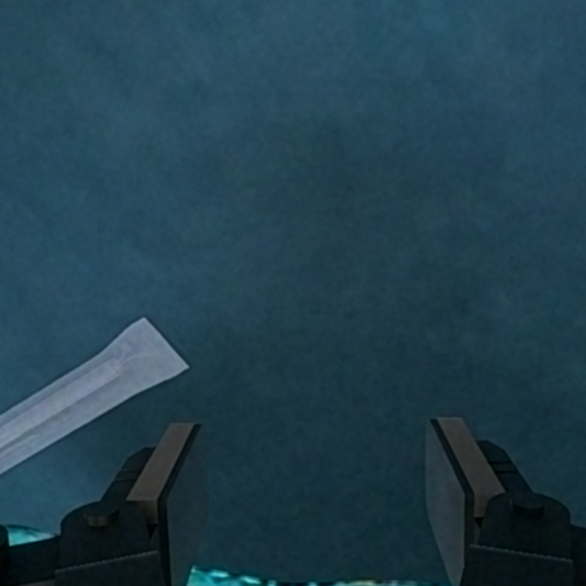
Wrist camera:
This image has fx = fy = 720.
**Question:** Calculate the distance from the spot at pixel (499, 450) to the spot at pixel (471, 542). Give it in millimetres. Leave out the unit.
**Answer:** 29

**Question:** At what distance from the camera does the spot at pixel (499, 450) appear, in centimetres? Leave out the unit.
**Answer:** 14.0

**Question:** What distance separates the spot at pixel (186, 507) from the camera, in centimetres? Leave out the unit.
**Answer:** 13.2

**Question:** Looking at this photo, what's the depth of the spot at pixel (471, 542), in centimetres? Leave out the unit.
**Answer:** 11.6

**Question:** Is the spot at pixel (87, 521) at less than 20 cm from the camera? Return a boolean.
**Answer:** true

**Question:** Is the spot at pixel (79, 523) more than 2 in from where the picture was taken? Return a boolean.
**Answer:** true

